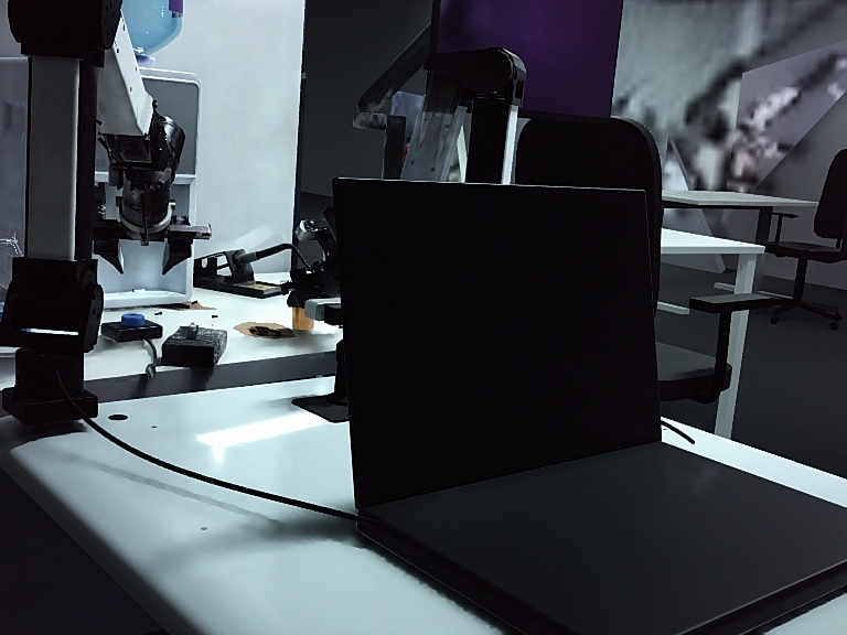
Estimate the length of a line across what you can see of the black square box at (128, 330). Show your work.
Actual span ≈ 8.5 cm
Edges: (100, 333), (163, 328)
Apparent span = √((163 − 100)² + (333 − 328)²) = 63 px
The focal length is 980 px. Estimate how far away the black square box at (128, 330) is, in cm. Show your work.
Distance from the camera = focal length × actual span / apparent span = 980 × 8.5 / 63 = 132.2 cm
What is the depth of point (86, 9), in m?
0.88
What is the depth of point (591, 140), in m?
2.38
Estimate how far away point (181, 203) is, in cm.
160.1
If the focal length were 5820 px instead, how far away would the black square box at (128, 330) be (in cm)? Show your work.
Distance from the camera = focal length × actual span / apparent span = 5820 × 8.5 / 63 = 785.2 cm
